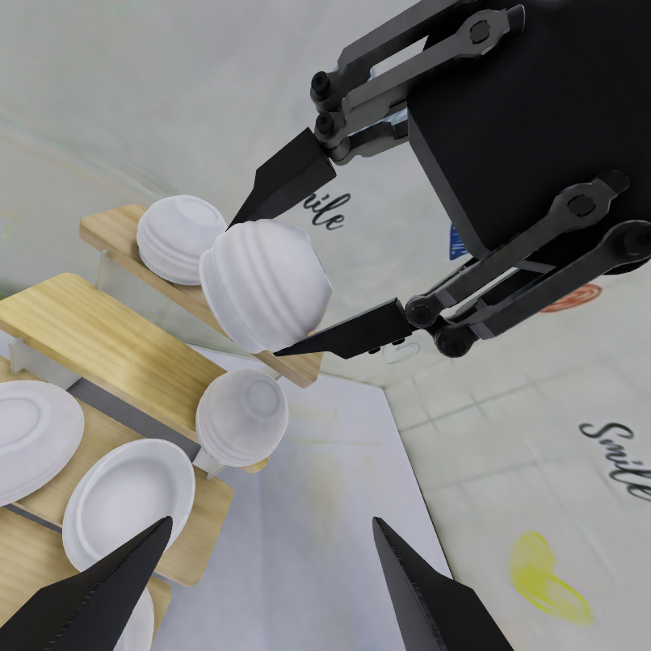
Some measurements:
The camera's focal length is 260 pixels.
### So how far away from us is the point at 462,75 in this picture?
A: 309 millimeters
B: 36 millimeters
C: 74 millimeters
D: 151 millimeters
C

### If I'm looking through this camera, how far away is the point at 202,588?
A: 138 millimeters
B: 237 millimeters
B

### Estimate how far from the lens the point at 55,495 is.
A: 141 millimeters
B: 68 millimeters
C: 33 millimeters
D: 293 millimeters
A

### What's the distance to the point at 580,48 from the camera position?
A: 106 millimeters
B: 269 millimeters
C: 169 millimeters
D: 66 millimeters
D

